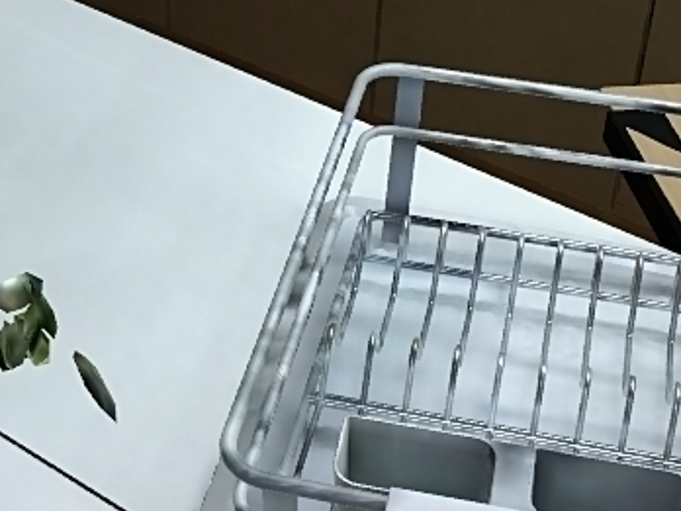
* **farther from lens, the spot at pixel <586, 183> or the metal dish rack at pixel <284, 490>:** The spot at pixel <586, 183>.
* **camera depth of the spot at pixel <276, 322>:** 785mm.
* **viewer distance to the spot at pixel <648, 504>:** 729mm.
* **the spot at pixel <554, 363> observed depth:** 967mm.
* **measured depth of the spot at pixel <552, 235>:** 1066mm.
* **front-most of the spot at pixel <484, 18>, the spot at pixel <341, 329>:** The spot at pixel <341, 329>.
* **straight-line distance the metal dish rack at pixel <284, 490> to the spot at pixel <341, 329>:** 249mm.
